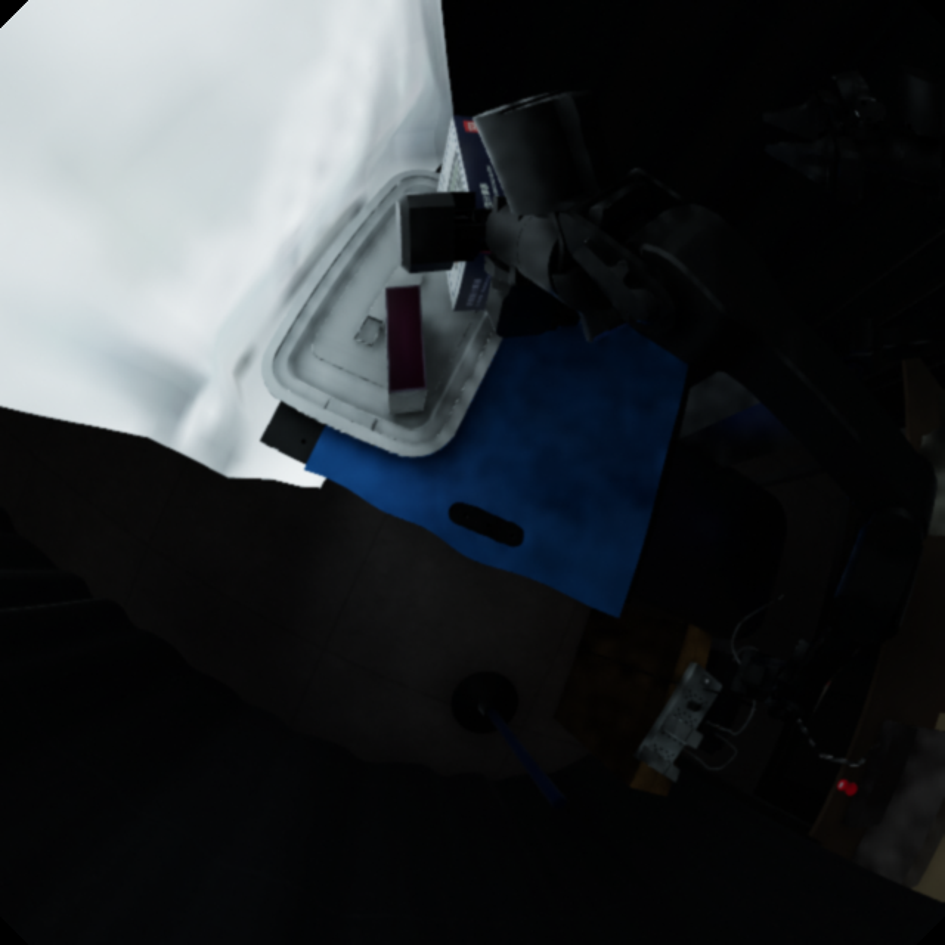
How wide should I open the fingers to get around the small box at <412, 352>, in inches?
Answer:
around 1.4in
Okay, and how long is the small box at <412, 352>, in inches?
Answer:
around 5.1in
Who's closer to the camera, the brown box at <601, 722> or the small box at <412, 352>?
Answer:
the small box
